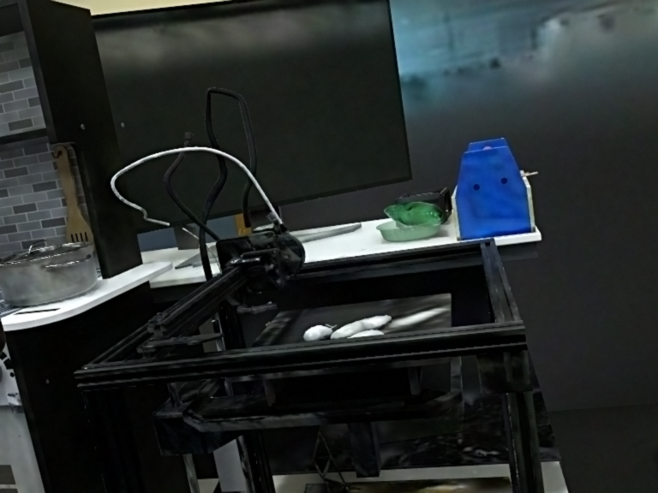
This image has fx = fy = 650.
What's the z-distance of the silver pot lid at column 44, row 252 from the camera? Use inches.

31.0 inches

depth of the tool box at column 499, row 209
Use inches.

36.8 inches

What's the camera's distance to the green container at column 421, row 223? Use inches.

40.0 inches

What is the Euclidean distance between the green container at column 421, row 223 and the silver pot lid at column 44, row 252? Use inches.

21.4 inches

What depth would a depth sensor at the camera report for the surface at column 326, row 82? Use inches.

48.1 inches

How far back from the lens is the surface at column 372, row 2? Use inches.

48.2 inches

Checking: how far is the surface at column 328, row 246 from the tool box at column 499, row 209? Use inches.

12.1 inches

